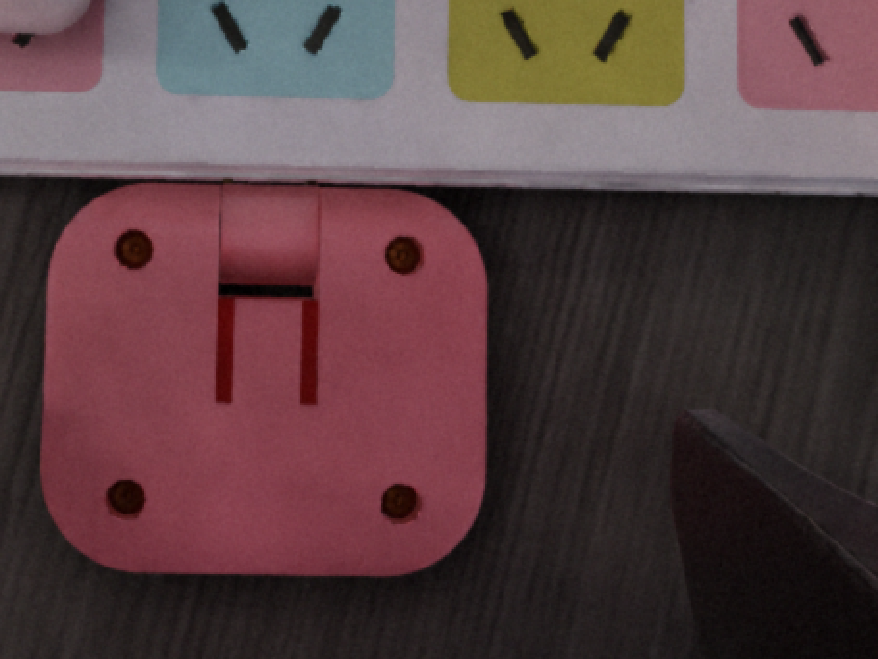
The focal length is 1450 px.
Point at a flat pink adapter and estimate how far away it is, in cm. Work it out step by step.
Position in the image: (154, 471)
Edges: (44, 374), (486, 381)
Size in pixels = √((486 − 44)² + (381 − 374)²) = 442 px
Physical size ≈ 6.5 cm
Distance from the camera = focal length × physical size / size in pixels = 1450 × 6.5 / 442 = 21.3 cm
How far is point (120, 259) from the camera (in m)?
0.22
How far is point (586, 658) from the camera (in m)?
0.23
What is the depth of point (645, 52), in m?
0.21
